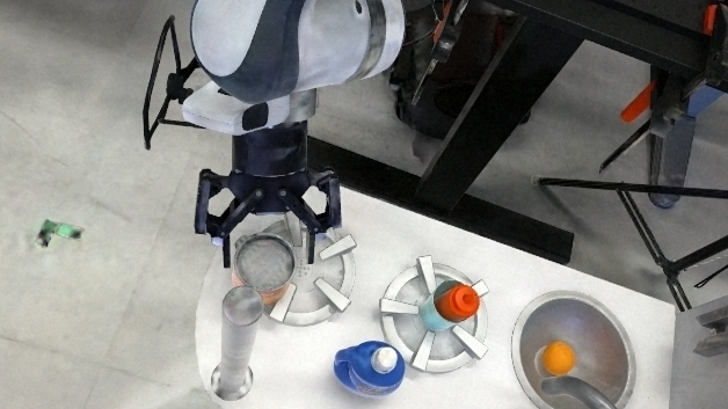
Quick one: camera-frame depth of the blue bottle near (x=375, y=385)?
From the lens, the blue bottle near (x=375, y=385) is about 654 mm away.
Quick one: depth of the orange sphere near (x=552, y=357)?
From the lens, the orange sphere near (x=552, y=357) is about 823 mm away.
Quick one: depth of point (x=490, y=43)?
From the lens, point (x=490, y=43) is about 1412 mm away.
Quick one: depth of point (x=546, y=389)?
From the lens, point (x=546, y=389) is about 673 mm away.
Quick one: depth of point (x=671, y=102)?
From the lens, point (x=671, y=102) is about 698 mm away.
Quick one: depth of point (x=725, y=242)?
From the lens, point (x=725, y=242) is about 1159 mm away.
